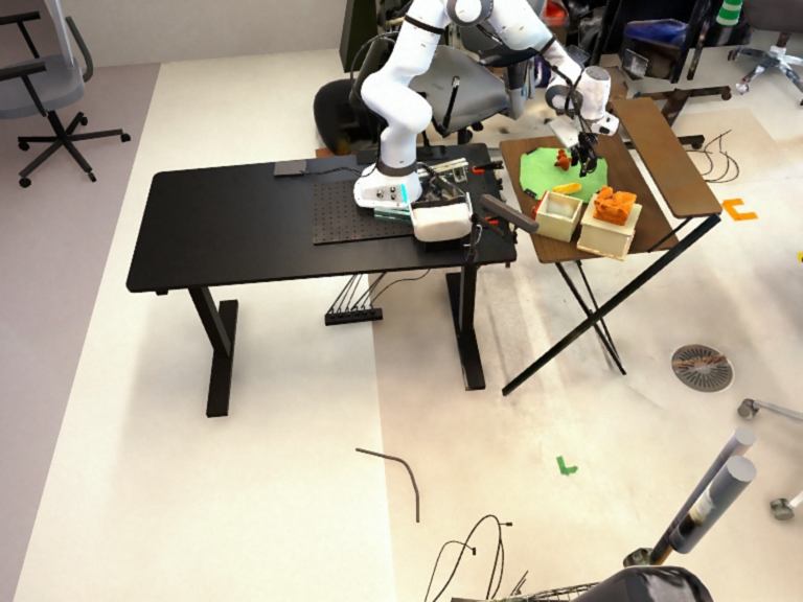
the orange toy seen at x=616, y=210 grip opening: 0.1m.
